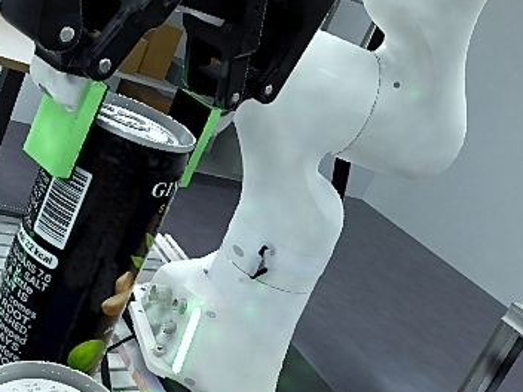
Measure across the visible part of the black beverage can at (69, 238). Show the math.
Actual size ≈ 4.9 cm
Opposite edges: (22, 218), (140, 270)
Size in pixels = sqrt((140 - 22)^2 + (270 - 218)^2) = 129 px
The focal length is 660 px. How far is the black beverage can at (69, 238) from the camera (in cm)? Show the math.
Depth = focal length * actual size / size in pixels = 660 * 4.9 / 129 = 25.1 cm
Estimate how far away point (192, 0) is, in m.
0.229
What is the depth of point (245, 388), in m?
0.695
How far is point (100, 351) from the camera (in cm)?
26.9
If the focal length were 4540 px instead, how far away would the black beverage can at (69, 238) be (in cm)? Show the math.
Depth = focal length * actual size / size in pixels = 4540 * 4.9 / 129 = 172.4 cm
